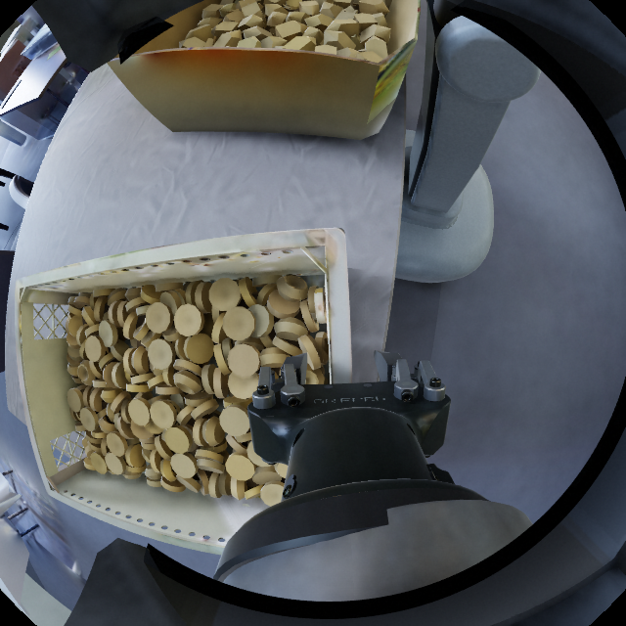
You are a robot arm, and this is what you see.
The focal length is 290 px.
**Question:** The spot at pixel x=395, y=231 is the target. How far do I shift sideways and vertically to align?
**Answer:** right 0.078 m, up 0.119 m

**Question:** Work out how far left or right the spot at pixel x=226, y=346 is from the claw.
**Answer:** left 0.126 m

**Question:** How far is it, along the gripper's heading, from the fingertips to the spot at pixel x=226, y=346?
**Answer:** 0.072 m

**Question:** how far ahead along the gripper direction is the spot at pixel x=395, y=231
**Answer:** 0.143 m

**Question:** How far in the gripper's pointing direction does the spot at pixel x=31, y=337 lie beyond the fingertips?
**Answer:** 0.010 m

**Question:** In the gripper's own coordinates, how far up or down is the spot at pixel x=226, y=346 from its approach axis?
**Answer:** down 0.018 m

